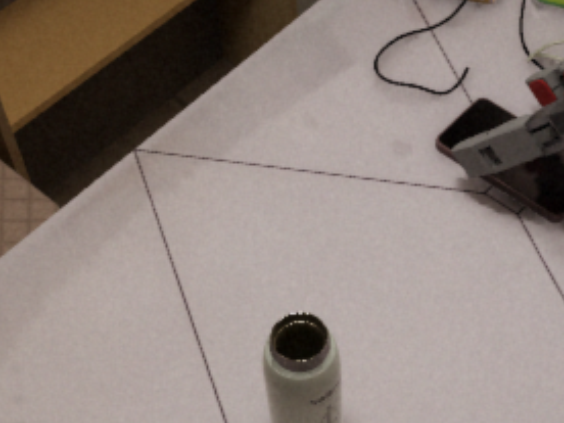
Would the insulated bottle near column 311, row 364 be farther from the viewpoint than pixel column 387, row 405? Nope
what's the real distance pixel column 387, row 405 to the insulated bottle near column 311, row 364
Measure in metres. Roughly 0.175m
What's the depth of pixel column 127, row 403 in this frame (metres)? Roughly 1.140m
